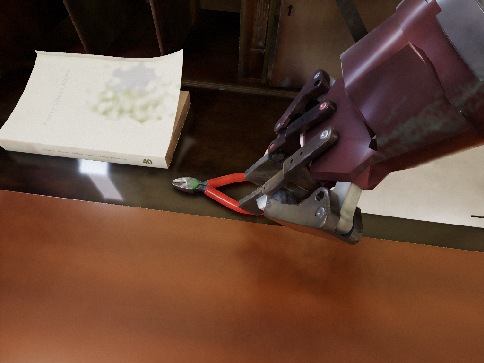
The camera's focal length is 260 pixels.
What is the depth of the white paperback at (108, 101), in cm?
32.0
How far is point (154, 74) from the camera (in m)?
0.324
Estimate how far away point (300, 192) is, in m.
0.186
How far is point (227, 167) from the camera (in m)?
0.309
